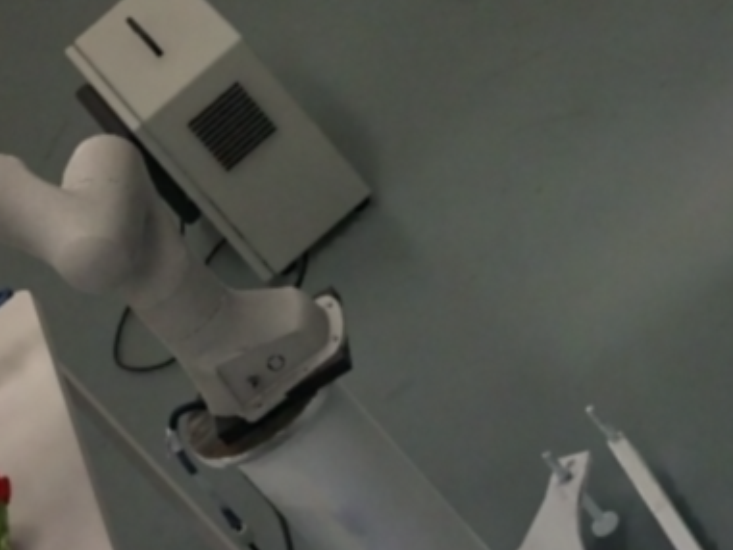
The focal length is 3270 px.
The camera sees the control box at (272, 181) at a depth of 19.6 ft.
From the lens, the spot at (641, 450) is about 16.7 ft away.
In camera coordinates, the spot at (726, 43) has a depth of 18.8 ft.
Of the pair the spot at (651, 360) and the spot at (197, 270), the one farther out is the spot at (651, 360).
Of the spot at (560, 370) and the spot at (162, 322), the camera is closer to the spot at (162, 322).
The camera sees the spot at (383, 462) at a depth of 14.6 ft.
